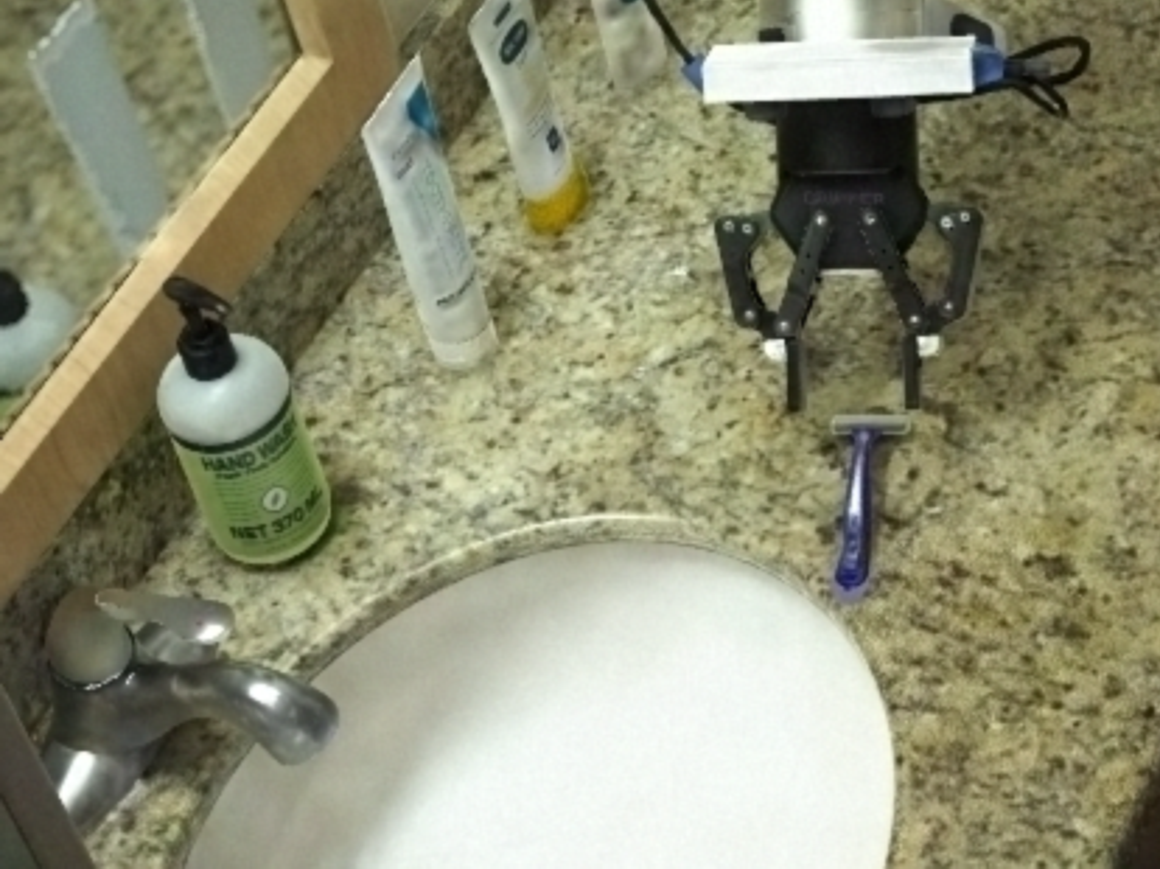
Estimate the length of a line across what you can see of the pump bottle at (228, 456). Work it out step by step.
Physical span ≈ 6.7 cm
Edges: (185, 473), (307, 428)
Apparent span = √((307 − 185)² + (473 − 428)²) = 130 px
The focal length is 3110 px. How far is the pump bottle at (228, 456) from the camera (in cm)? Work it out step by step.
Distance = focal length × physical span / apparent span = 3110 × 6.7 / 130 = 160.3 cm
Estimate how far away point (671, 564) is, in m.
1.67
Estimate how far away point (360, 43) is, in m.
1.75
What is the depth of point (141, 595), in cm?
149.5
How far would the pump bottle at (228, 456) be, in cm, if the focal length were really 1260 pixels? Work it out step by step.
Distance = focal length × physical span / apparent span = 1260 × 6.7 / 130 = 64.9 cm
